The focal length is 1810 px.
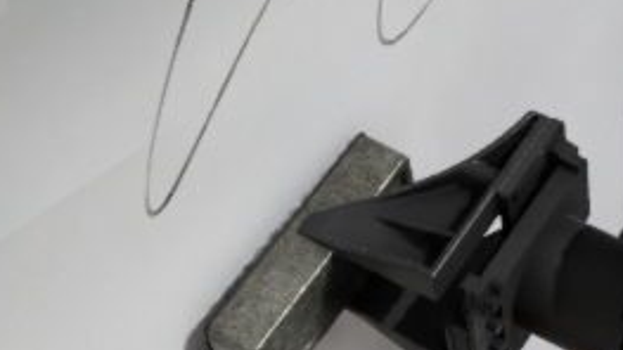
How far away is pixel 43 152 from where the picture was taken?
68.0 cm

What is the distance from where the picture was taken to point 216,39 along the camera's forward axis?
28.97 inches

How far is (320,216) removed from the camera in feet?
2.75

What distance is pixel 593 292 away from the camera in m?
0.79

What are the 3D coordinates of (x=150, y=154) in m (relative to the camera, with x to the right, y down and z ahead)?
(-0.065, -0.008, 0.737)

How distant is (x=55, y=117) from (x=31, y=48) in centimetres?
3.8

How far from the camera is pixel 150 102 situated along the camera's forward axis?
0.72 m

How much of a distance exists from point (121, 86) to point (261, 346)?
0.532 ft

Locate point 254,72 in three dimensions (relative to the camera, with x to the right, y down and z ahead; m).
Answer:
(-0.024, -0.044, 0.771)

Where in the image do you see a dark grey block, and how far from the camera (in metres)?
(266, 299), 0.819 metres

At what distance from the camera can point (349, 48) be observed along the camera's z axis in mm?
825

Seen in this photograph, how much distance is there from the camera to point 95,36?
2.204 feet

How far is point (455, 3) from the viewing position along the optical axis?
2.913 feet
